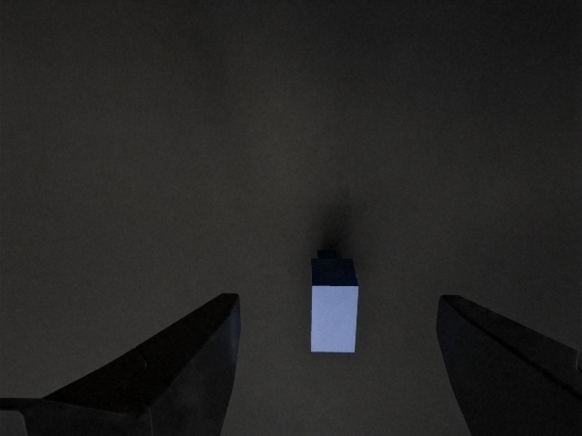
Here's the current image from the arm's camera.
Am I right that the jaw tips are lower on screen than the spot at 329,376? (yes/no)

No.

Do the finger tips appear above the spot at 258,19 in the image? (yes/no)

No.

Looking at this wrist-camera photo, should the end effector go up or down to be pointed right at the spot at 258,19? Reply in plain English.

Go up to aim at the spot at 258,19.

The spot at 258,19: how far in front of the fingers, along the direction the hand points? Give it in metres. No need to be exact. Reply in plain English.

0.03 meters in the pointing direction.

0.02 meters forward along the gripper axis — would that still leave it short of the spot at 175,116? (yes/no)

Yes.

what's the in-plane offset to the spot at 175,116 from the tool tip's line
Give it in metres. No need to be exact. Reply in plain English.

Roughly 0.04 meters to the left and 0.04 meters up.

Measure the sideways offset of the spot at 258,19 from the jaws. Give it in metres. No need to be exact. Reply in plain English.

I'd say 0.02 meters to the left.

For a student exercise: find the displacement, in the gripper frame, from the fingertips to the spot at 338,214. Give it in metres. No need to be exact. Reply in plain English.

The fingertips need to go 0.00 meters to the right, 0.01 meters up and 0.04 meters forward.

